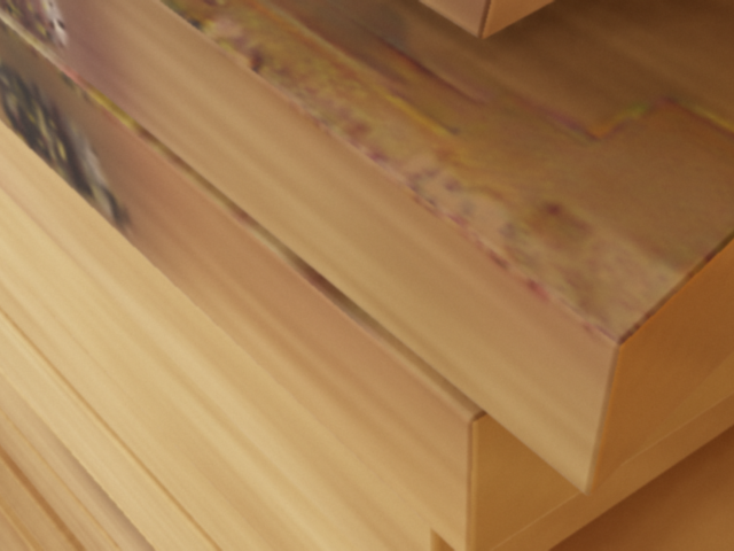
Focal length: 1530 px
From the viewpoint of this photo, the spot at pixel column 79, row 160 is 46 centimetres away.
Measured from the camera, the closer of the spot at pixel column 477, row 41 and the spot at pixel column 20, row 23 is the spot at pixel column 477, row 41.
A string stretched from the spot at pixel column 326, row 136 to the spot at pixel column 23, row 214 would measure 24 centimetres.
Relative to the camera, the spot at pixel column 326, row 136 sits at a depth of 35 centimetres.
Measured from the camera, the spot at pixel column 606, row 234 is 31 centimetres away.
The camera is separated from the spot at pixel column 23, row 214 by 56 centimetres.
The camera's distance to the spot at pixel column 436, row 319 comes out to 34 centimetres.
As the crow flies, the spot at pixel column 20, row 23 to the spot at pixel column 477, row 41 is 17 centimetres.
